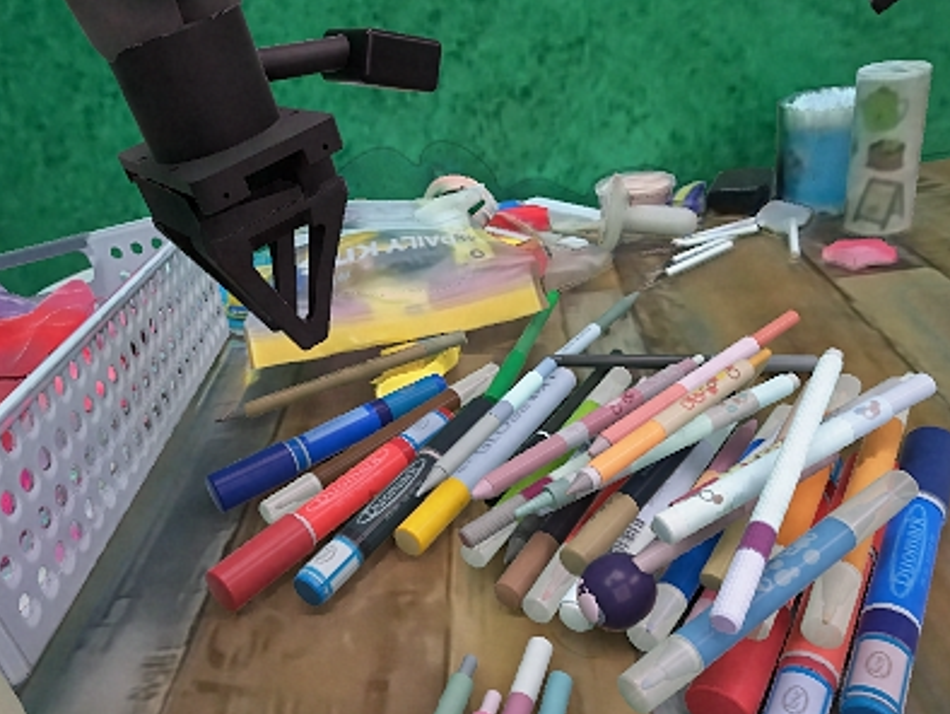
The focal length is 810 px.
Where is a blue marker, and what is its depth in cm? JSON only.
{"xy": [237, 488], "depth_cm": 38.5}
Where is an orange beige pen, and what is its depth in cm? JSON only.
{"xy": [690, 408], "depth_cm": 32.5}
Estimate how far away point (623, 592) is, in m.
0.268
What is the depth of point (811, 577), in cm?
24.6
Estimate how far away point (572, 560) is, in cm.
29.1
